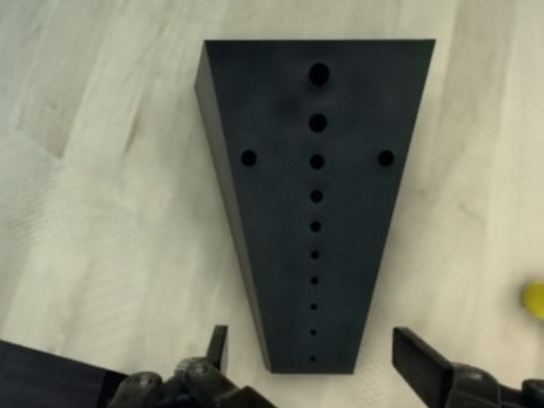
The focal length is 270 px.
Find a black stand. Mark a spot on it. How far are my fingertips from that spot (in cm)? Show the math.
Where the fingertips would meet: at (303, 330), depth: about 15.8 cm
Black stand: at (279, 131), depth: about 15.3 cm
Ahead = object depth - fingertip depth = 15.3 - 15.8 = -0.5 cm
Right of the fingertips: about -1.5 cm
Down from the fingertips: about -11.5 cm
Distance = sqrt(ahead^2 + right^2 + down^2) = sqrt((-0.5)^2 + (-1.5)^2 + (-11.5)^2) = 11.6 cm
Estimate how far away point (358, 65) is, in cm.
15.0
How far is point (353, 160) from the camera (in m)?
0.153
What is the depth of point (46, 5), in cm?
20.8
